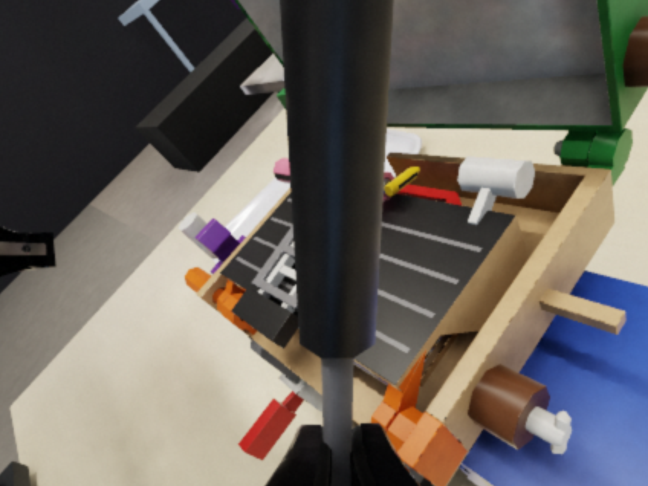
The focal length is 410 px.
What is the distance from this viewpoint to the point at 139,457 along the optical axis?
1.255 ft

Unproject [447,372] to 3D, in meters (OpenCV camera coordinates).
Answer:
(0.047, 0.050, 0.152)

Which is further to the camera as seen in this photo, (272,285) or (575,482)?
(272,285)

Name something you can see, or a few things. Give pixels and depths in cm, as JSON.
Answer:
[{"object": "red block", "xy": [265, 434], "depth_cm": 24.6}]

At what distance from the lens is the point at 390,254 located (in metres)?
0.169

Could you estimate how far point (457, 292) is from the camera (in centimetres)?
13.9

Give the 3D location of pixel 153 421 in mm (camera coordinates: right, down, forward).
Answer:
(-172, 183, 408)

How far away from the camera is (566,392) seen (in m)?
0.146

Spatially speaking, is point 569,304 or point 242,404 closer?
point 569,304

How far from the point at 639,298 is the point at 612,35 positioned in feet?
0.314

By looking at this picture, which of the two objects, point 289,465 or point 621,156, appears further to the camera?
point 621,156

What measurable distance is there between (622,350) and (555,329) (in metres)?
0.024

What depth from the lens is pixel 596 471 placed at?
0.410 ft

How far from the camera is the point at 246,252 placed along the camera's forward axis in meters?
0.231

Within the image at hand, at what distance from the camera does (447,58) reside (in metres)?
0.205

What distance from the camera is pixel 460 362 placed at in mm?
127

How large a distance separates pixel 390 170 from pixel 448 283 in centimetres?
34.2

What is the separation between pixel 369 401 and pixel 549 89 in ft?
0.479
